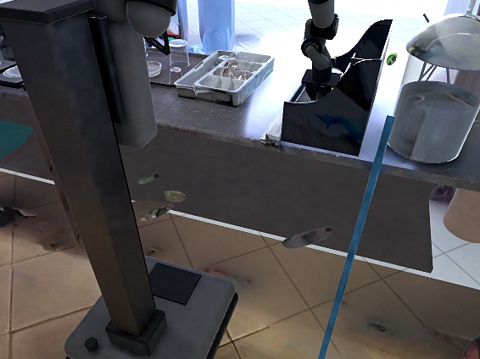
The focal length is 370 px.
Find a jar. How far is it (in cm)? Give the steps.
Location: (436, 113)
Edges: (425, 162), (451, 67)
Size in the image = sqrt((451 - 425)**2 + (162 - 67)**2) = 98 px
Real size ~ 24.9 cm
Depth = focal length * real size / size in the image = 370 * 24.9 / 98 = 94.0 cm
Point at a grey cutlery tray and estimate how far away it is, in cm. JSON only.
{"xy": [198, 76], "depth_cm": 144.2}
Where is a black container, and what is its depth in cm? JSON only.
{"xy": [357, 84], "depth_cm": 91.9}
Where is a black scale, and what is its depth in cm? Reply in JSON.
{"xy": [6, 80], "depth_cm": 135.3}
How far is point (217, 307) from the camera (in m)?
1.38
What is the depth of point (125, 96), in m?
0.81
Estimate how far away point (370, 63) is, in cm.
87.9
